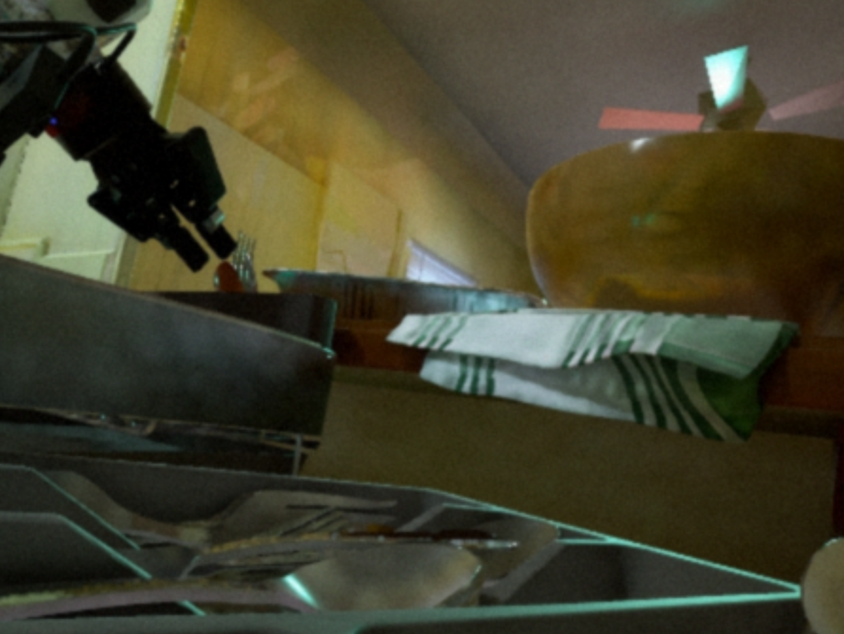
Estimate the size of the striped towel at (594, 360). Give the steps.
True span ≈ 23.0 cm
Edge pixels: (388, 335), (758, 381)
Span in the image = √((758 - 388)² + (381 - 335)²) = 373 px
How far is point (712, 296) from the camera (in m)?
0.392
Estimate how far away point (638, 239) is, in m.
0.405
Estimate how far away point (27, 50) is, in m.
0.402
